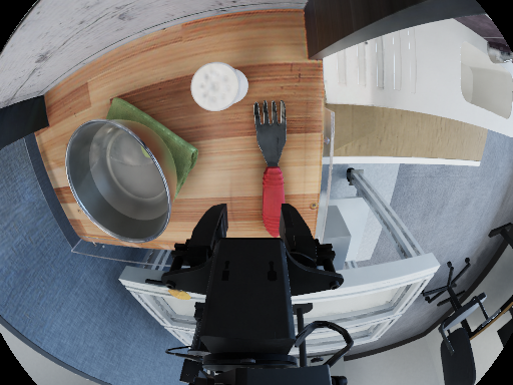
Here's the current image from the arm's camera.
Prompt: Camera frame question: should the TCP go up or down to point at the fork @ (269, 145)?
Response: up

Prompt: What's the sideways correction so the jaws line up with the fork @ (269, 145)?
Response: 13 mm right

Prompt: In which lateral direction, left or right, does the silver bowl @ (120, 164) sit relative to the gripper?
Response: left

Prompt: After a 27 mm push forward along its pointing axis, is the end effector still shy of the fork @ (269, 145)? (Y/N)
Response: Y

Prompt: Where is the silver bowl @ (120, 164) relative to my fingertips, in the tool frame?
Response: 142 mm left, 29 mm up, 46 mm forward

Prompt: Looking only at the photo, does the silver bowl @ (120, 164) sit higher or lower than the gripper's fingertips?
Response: higher

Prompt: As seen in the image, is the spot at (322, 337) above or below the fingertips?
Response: below

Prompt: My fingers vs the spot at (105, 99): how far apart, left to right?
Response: 152 mm left

